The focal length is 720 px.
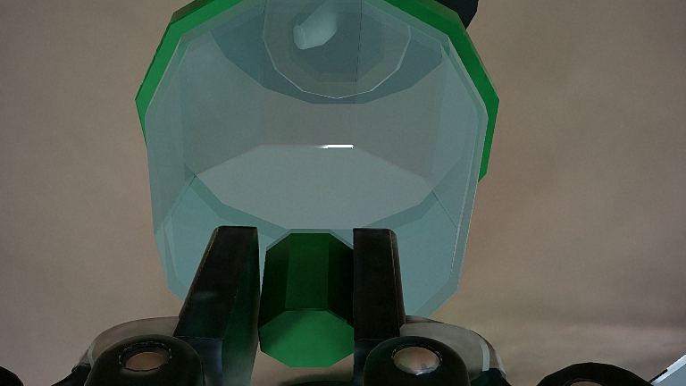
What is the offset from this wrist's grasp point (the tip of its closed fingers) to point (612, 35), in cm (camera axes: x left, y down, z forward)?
(-13.3, -9.1, 21.4)

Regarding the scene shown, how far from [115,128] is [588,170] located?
255mm

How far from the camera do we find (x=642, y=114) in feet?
1.22

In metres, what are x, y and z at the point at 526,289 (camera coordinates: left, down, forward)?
(-0.118, 0.062, 0.463)

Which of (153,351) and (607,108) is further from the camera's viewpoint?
(607,108)

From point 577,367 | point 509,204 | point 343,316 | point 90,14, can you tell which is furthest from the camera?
point 509,204

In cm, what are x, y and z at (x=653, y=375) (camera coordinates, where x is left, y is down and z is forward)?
(-22.9, 13.5, 53.0)

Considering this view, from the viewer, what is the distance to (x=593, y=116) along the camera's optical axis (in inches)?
14.64

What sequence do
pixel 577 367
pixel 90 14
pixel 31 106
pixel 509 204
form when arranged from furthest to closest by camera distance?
pixel 509 204, pixel 31 106, pixel 90 14, pixel 577 367

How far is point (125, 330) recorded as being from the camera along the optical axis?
0.09 meters

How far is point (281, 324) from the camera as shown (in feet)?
0.38

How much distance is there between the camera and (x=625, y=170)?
396 mm

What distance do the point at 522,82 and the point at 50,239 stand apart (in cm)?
28.6

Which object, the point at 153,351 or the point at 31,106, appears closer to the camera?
the point at 153,351

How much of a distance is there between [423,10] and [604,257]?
1.146 feet

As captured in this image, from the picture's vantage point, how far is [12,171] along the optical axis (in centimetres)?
39.4

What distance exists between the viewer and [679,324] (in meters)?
0.49

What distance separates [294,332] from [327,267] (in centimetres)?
1.2

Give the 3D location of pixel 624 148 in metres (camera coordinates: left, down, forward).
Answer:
(-0.151, -0.024, 0.386)

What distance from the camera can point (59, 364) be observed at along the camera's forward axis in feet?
1.69

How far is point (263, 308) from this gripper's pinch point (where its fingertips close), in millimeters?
12

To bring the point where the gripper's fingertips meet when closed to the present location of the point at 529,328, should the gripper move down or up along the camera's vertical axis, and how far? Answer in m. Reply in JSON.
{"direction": "down", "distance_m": 0.076}

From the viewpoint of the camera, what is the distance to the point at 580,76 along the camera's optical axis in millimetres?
355

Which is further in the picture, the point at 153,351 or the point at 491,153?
the point at 491,153

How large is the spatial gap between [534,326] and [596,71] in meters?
0.20

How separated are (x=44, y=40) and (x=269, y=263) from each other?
0.27 meters

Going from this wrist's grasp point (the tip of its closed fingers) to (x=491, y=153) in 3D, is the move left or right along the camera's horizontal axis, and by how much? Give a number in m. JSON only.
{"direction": "right", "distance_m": 0.086}
